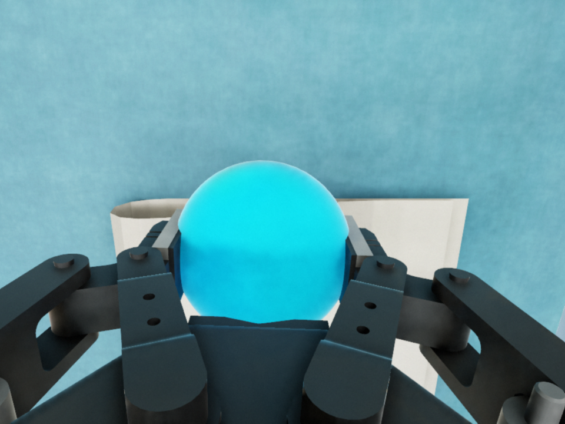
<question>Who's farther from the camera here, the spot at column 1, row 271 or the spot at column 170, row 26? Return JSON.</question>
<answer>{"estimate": "spot at column 1, row 271"}</answer>
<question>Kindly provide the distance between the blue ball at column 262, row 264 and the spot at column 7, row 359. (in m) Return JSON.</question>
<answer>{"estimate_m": 0.063}</answer>
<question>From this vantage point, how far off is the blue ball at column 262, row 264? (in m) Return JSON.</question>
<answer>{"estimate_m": 0.114}</answer>
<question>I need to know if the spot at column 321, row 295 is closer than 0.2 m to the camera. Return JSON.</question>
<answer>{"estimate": true}</answer>
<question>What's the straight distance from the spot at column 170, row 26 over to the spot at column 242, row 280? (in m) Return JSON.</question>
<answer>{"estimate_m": 0.168}</answer>
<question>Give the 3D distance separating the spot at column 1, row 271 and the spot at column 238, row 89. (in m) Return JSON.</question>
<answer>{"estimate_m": 0.205}</answer>
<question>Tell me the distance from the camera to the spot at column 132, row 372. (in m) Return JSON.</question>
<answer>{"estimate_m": 0.059}</answer>
